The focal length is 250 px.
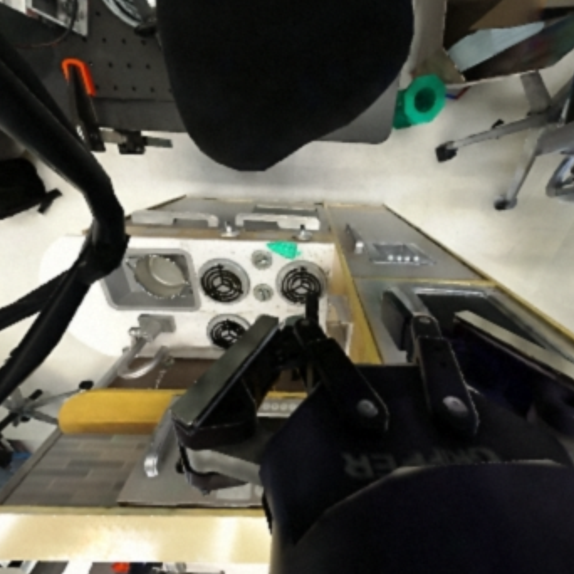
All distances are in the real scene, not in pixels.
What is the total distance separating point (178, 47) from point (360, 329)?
32.2 centimetres

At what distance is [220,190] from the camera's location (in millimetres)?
1095

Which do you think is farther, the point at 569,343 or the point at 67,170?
the point at 569,343

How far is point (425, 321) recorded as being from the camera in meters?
0.117

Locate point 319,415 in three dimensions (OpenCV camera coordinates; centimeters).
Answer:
(1.2, 3.7, 7.8)

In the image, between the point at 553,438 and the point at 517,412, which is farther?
the point at 517,412

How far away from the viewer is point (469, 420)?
0.213ft

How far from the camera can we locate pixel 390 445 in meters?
0.067

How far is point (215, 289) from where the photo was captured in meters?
0.664

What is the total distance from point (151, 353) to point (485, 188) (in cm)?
143.7

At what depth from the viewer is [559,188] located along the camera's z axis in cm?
56.7

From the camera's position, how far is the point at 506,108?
82.1 centimetres

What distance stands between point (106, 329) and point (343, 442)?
0.886 m

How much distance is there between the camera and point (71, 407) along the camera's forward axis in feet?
1.839

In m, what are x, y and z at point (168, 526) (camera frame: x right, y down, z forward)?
(-0.148, 0.312, 0.378)

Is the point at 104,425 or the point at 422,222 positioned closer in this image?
the point at 104,425

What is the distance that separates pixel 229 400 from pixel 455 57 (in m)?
0.969
